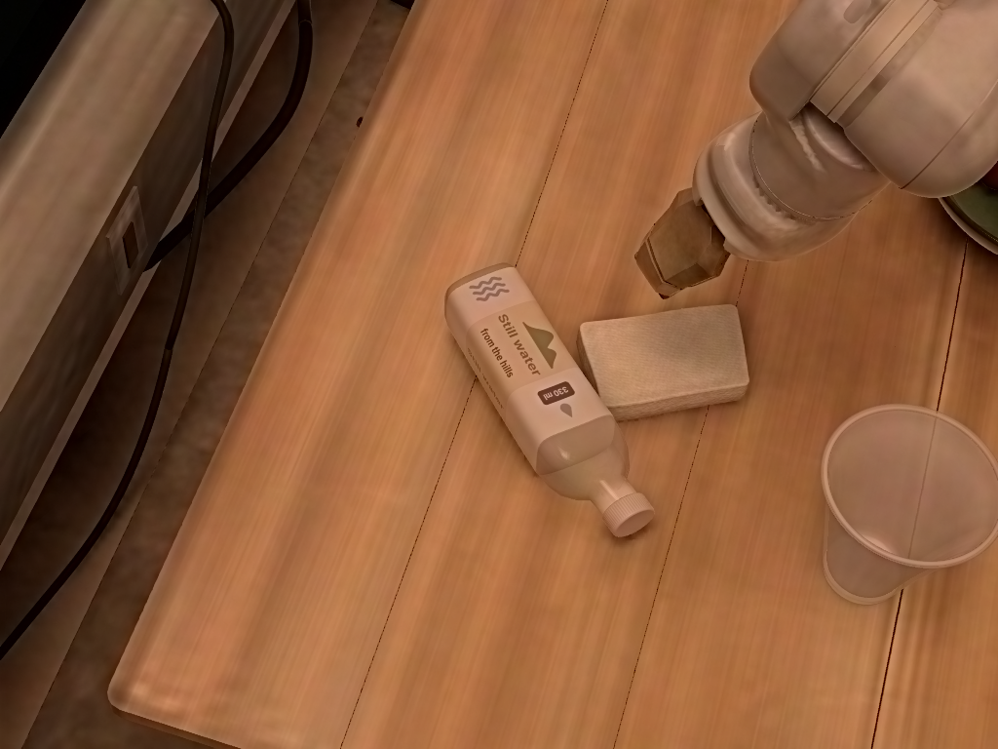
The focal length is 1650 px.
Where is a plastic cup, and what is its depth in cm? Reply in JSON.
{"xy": [882, 473], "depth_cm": 105.6}
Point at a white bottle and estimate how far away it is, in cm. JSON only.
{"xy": [557, 434], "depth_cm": 106.9}
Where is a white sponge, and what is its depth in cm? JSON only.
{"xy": [618, 364], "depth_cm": 114.1}
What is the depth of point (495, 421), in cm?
113.2
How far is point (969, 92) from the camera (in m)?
0.79
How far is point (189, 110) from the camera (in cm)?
137.1
